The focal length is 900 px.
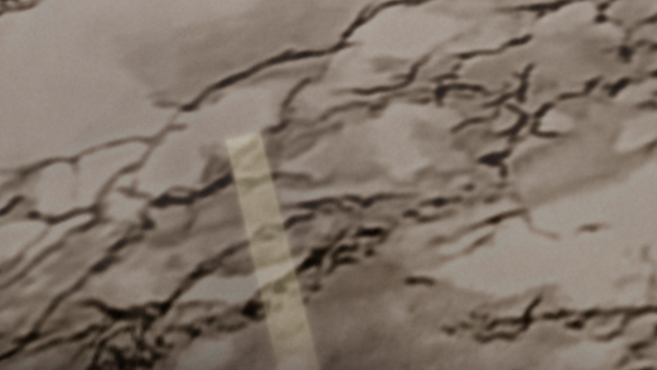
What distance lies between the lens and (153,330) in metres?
0.161

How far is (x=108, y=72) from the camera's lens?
18.9 centimetres

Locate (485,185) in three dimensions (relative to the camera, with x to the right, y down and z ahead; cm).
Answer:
(3.0, 0.0, 17.4)

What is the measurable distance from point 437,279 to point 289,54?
0.059 meters

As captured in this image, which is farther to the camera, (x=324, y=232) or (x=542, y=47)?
(x=542, y=47)

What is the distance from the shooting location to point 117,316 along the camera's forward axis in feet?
0.532

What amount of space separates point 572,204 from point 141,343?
84mm

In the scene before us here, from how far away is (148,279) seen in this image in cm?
16.5

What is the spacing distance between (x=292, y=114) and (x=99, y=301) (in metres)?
0.053

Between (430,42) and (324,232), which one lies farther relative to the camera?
(430,42)

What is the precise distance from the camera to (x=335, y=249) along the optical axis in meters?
0.168

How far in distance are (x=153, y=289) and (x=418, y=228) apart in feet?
0.165

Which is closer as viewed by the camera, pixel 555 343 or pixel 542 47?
pixel 555 343

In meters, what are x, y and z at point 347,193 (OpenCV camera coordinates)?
(0.004, 0.002, 0.173)

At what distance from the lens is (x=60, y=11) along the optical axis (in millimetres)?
197

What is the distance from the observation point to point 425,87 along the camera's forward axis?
185 mm

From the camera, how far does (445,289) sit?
0.164m

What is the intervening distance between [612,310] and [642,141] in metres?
0.037

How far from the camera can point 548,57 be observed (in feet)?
0.618

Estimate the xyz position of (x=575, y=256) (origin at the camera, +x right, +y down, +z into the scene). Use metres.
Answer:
(0.045, 0.013, 0.166)

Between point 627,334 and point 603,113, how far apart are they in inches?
1.82
